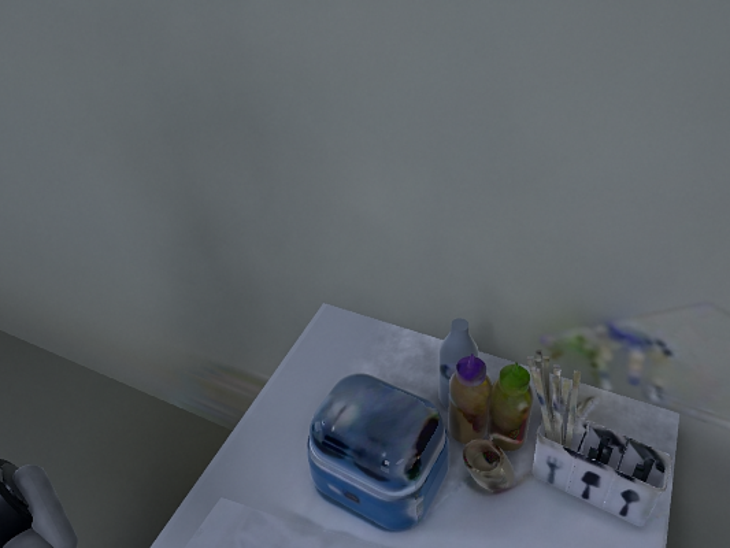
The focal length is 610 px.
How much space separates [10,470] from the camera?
669 mm

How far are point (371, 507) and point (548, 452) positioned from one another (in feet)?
0.903

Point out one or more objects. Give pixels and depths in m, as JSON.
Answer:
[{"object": "purple capped sauce bottle", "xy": [469, 413], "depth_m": 0.953}, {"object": "beige hollow cylinder", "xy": [488, 455], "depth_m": 0.960}, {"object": "white utensil caddy", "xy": [597, 476], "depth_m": 0.869}, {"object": "green capped sauce bottle", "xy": [508, 429], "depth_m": 0.955}, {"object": "blue lidded container", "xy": [362, 502], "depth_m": 0.906}, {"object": "blue domed container", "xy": [369, 434], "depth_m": 0.875}]

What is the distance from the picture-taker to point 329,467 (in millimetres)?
911

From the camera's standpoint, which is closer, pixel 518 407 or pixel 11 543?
pixel 11 543

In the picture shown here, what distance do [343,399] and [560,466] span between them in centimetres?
34.1

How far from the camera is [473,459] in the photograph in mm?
956

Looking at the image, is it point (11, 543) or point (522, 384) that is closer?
point (11, 543)

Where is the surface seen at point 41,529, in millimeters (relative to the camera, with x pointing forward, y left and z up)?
(645, 344, -272)

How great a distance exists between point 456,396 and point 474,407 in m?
0.033

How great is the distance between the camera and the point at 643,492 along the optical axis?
835 millimetres

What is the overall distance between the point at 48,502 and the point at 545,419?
25.97 inches

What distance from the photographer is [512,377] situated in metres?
0.912

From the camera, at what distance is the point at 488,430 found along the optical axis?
1.006m

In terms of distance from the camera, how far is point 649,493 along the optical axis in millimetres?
829

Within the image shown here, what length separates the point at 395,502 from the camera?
866 millimetres

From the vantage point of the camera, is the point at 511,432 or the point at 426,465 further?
the point at 511,432

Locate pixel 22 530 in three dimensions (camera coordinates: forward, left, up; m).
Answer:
(0.647, 0.365, -0.275)
